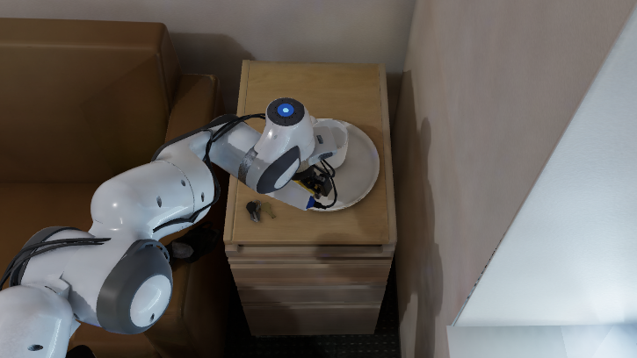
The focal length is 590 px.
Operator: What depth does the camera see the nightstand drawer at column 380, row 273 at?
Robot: The depth is 147 cm.
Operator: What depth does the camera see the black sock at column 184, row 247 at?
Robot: The depth is 133 cm.
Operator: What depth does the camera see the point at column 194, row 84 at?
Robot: The depth is 167 cm.
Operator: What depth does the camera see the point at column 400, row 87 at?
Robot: The depth is 201 cm.
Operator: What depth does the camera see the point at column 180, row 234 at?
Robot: The depth is 142 cm.
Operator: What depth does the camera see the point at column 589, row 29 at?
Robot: The depth is 58 cm.
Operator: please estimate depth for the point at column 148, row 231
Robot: Approximately 82 cm.
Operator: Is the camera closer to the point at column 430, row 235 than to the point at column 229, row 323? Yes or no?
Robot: yes
